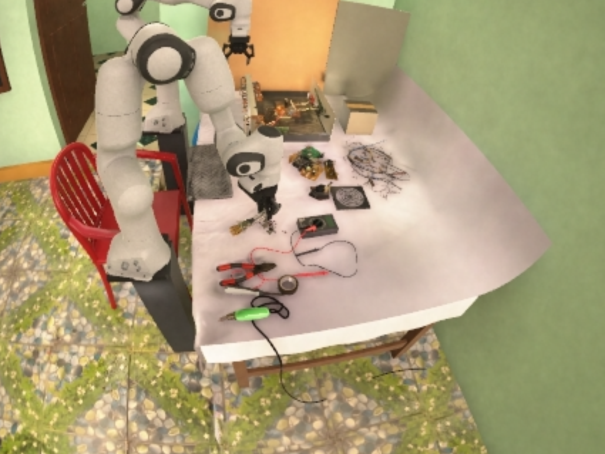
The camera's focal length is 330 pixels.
Work out which of the red plastic chair @ <97, 236> and the cardboard box @ <358, 118> is closer to the camera.
The red plastic chair.

Say the depth of point <74, 350>. Round it.
~4 feet.

From the camera, how far is point <365, 66>? Round it.
~6 feet.

Between point <195, 121> and the dark grey multimeter @ <312, 225>, what's closest to the camera?
The dark grey multimeter @ <312, 225>.

